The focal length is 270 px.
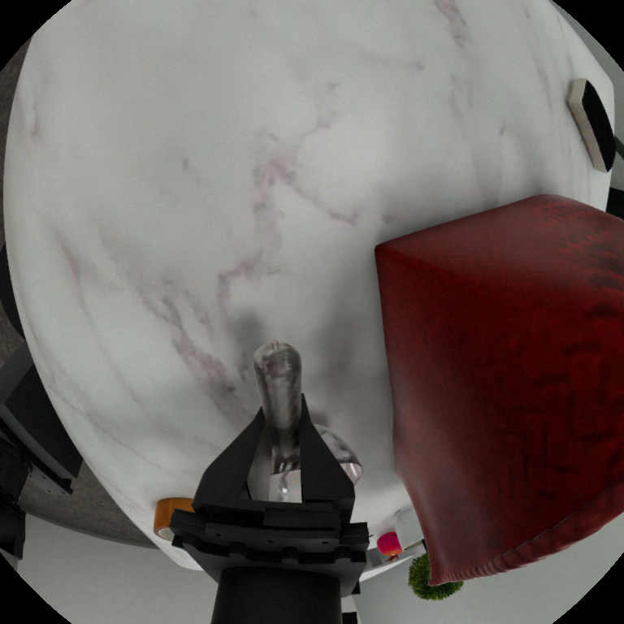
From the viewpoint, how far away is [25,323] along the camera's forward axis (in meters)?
0.13

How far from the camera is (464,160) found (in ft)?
0.47

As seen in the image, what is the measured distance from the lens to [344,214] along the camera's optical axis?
14.7 cm

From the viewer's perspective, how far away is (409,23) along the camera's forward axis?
0.09 m

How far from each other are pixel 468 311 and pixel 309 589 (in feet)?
0.43

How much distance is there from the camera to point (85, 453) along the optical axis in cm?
19.9

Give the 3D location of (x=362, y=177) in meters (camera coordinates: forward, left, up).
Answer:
(0.139, -0.029, 0.076)

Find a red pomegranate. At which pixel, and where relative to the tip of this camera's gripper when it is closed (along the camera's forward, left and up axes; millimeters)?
(387, 545), offset (318, -203, -529)

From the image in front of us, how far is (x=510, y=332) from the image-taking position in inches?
2.99

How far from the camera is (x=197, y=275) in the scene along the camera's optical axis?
14.4cm

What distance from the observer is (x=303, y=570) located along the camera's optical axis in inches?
2.92

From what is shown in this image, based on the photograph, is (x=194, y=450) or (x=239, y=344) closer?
(x=239, y=344)

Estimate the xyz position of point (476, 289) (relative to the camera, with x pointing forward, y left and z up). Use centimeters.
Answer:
(9.3, -6.4, 0.9)

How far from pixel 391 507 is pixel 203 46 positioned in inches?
25.16

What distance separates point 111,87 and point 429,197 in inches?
7.92

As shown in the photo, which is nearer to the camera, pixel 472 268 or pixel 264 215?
pixel 472 268

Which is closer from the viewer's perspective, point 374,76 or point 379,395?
point 374,76

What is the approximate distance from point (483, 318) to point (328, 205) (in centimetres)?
9.9
